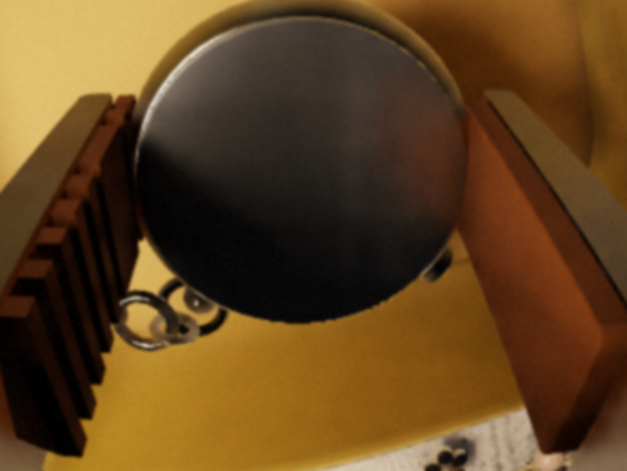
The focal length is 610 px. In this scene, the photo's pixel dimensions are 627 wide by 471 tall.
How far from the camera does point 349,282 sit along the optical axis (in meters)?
0.070

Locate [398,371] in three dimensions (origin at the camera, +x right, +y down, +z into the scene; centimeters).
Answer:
(1.6, 2.5, 11.1)

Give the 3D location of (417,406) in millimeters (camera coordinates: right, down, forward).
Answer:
(18, 30, 101)

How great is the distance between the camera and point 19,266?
4.1 cm

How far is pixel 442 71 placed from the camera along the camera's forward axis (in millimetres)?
61

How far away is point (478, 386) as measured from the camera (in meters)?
0.101

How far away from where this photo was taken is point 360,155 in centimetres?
6.3

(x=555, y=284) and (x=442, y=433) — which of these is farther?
(x=442, y=433)

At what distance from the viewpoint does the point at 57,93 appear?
0.121 m

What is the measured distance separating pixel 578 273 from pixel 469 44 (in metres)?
0.094

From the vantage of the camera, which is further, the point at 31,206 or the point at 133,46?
the point at 133,46

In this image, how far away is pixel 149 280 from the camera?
0.138 metres

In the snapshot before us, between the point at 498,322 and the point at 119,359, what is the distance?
10.0 cm

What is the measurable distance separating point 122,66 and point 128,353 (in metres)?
0.065

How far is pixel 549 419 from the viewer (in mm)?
44

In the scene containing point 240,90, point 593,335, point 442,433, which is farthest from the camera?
point 442,433

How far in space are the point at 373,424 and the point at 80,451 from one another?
0.064m

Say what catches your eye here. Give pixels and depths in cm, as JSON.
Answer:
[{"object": "round pendant keychain", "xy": [298, 175], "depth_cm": 6.3}]
